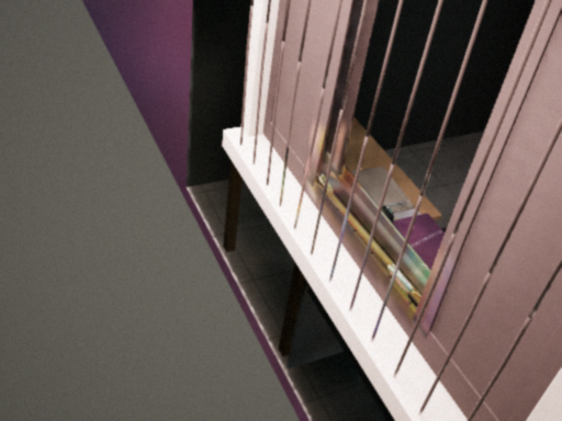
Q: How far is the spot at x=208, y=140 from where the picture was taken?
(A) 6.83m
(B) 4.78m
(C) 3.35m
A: C
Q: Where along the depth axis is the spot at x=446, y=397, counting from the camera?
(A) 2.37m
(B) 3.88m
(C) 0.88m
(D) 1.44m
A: D
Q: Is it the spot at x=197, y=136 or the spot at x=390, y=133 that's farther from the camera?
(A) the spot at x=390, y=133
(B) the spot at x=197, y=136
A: A
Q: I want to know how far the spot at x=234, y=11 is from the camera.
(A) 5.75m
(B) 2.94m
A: B
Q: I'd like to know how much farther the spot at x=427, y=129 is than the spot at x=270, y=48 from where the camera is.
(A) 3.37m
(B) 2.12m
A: B
